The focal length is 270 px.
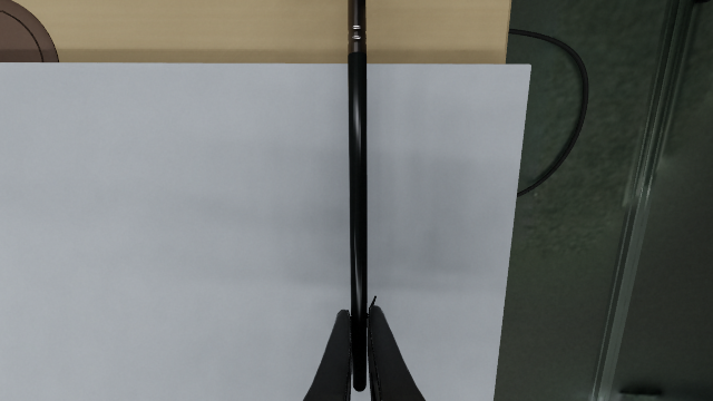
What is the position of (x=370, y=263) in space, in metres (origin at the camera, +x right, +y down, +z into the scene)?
(0.007, 0.030, 0.131)

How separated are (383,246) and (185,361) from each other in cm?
12.0

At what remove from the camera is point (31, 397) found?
14.6cm

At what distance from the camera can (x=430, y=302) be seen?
0.440ft

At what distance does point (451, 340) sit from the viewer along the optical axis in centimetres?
13.8

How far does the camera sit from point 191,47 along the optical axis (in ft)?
0.438

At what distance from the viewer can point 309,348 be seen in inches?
5.48

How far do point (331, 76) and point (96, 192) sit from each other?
120mm

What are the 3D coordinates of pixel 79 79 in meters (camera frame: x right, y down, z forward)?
(-0.119, -0.052, 0.117)

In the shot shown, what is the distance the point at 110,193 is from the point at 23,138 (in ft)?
0.140

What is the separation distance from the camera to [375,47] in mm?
133

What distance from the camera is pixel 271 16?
0.131m

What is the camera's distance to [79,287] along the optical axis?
0.134 m

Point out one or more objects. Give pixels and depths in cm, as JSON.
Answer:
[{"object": "black eyebrow brush", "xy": [355, 164], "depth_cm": 8.3}]

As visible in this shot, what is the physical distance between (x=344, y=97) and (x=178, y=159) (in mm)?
80

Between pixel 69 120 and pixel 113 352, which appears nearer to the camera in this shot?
pixel 69 120
